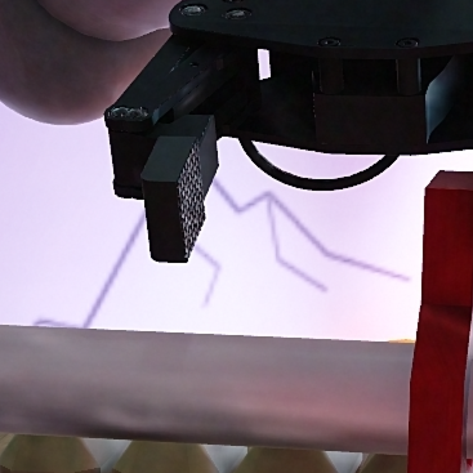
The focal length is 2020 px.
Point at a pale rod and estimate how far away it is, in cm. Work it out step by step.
Position in the image: (174, 391)
Edge pixels: (126, 439), (132, 330)
Size in pixels = √((132 - 126)² + (439 - 330)²) = 109 px
Physical size ≈ 2.2 cm
Distance from the camera = focal length × physical size / size in pixels = 2020 × 2.2 / 109 = 40.8 cm
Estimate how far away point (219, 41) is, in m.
0.42
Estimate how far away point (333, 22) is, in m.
0.42
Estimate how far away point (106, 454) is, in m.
0.50
